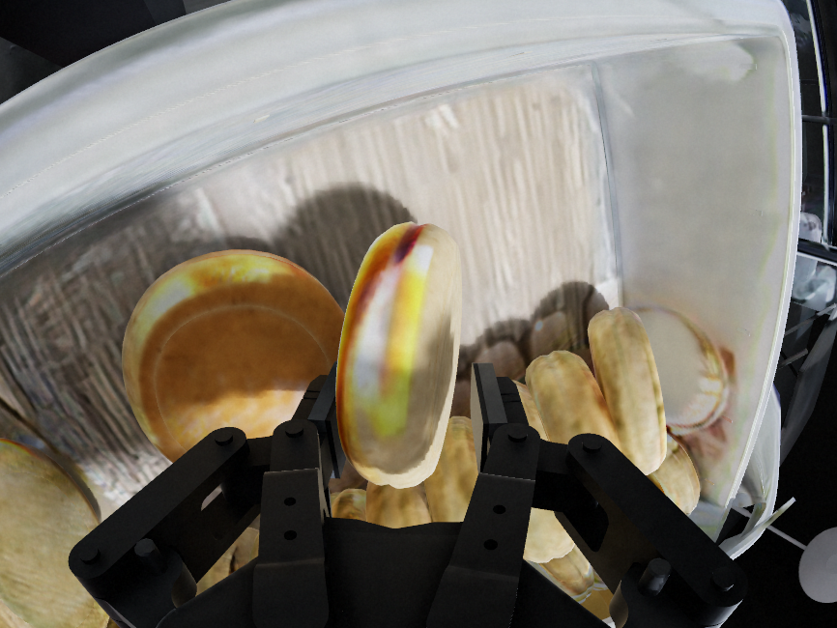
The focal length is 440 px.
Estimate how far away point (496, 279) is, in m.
0.219
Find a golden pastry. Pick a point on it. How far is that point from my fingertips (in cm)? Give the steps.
Where the fingertips would meet: pixel (413, 393), depth ≈ 14.5 cm
Golden pastry: pixel (391, 303), depth ≈ 11.5 cm
Forward = object depth - fingertip depth = 11.5 - 14.5 = -3.0 cm
Right of the fingertips ≈ -0.4 cm
Down from the fingertips ≈ -3.2 cm
Distance = sqrt(forward^2 + right^2 + down^2) = sqrt((-3.0)^2 + (-0.4)^2 + (-3.2)^2) = 4.4 cm
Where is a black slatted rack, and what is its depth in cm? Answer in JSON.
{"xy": [831, 34], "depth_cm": 56.3}
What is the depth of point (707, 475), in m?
0.252
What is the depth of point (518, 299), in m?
0.229
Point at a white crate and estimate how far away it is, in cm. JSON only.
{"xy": [704, 80], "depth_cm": 16.0}
